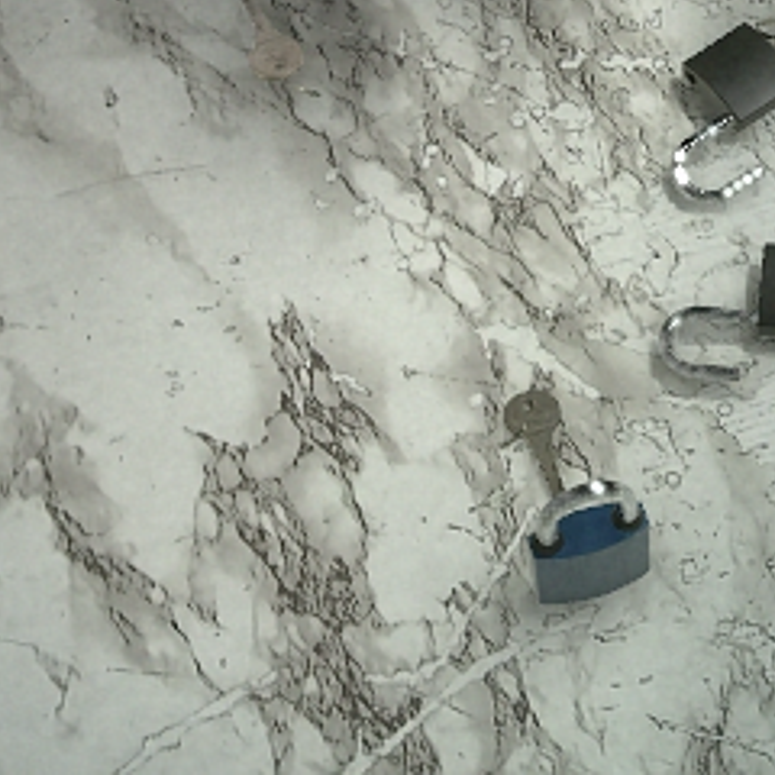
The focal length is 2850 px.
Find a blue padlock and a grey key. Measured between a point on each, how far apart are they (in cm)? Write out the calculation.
Blue padlock: pixel (621, 531), depth ≈ 88.2 cm
Grey key: pixel (524, 421), depth ≈ 94.3 cm
Gap across the image ≈ 3.7 cm
Depth gap = 94.3 - 88.2 = 6.1 cm
Total distance = sqrt(gap across the image^2 + depth gap^2) = sqrt(3.7^2 + 6.1^2) = 7.1 cm
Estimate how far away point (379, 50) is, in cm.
103.7
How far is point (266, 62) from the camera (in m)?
1.04
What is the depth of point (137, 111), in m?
1.03
